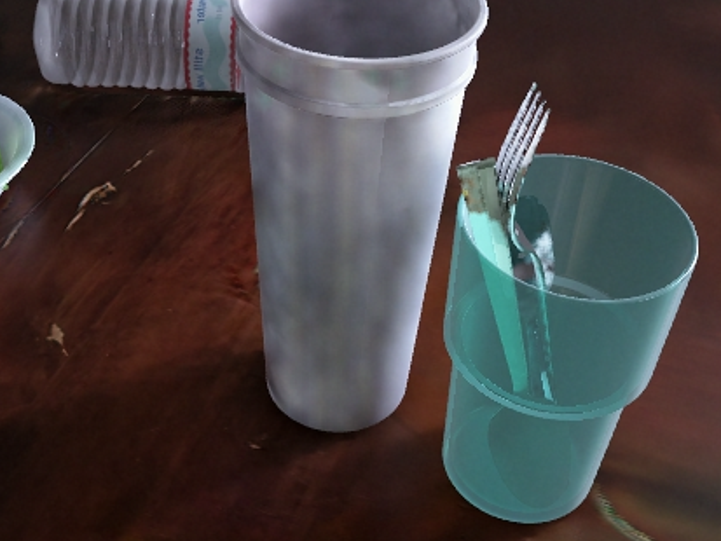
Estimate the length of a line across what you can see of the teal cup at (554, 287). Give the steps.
Real size ≈ 15.3 cm
Edge pixels: (471, 502), (604, 162)
Apparent size = sqrt((604 - 471)^2 + (502 - 162)^2) = 365 px
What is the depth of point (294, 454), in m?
0.455
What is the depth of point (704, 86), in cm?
71.7
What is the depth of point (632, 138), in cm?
66.3
